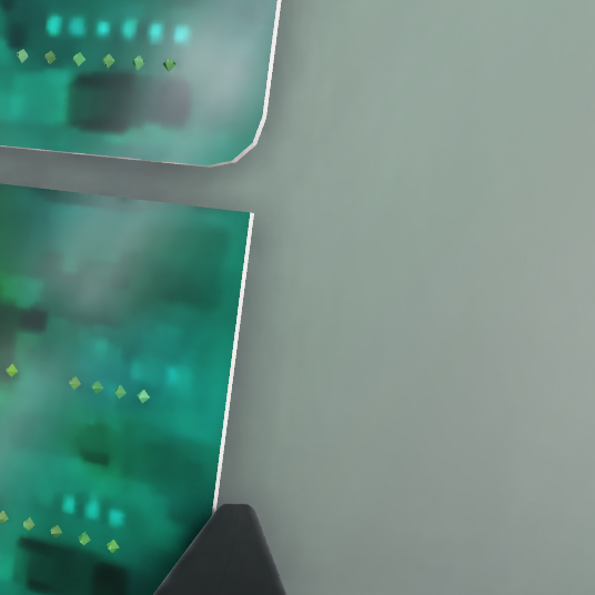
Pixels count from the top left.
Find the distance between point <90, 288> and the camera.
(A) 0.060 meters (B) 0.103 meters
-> (B)
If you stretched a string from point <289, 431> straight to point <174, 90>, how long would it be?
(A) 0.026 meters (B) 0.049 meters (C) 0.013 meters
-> (B)
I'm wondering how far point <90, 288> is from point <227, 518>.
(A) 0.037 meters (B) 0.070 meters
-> (A)
